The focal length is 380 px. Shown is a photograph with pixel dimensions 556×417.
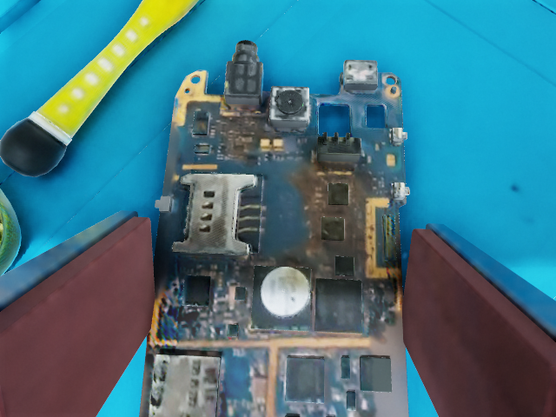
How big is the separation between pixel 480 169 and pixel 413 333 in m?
0.049

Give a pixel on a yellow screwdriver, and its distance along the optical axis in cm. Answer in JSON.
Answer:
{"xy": [34, 142], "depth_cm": 8.6}

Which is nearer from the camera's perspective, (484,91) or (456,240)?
(456,240)

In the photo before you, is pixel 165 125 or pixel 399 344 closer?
pixel 399 344

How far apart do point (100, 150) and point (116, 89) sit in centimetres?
1.8

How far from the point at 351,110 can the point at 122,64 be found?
59 millimetres

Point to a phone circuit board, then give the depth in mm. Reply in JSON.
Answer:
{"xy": [309, 301], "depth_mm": 78}

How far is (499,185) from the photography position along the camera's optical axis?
9.4 cm

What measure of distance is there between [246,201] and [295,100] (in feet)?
0.085

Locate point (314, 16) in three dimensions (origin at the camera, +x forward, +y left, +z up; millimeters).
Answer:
(108, -10, 55)

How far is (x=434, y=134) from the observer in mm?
98

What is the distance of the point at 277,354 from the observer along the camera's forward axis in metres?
0.076

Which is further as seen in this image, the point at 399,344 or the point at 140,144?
the point at 140,144

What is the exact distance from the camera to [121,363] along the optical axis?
6.4cm

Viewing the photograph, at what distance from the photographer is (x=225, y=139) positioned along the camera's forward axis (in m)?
0.089

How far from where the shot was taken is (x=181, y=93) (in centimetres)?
9.3

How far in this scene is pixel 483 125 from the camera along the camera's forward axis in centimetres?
9.9

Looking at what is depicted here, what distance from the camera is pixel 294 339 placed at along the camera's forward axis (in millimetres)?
76

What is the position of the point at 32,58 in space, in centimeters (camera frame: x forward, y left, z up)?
(10.5, 6.8, 4.2)
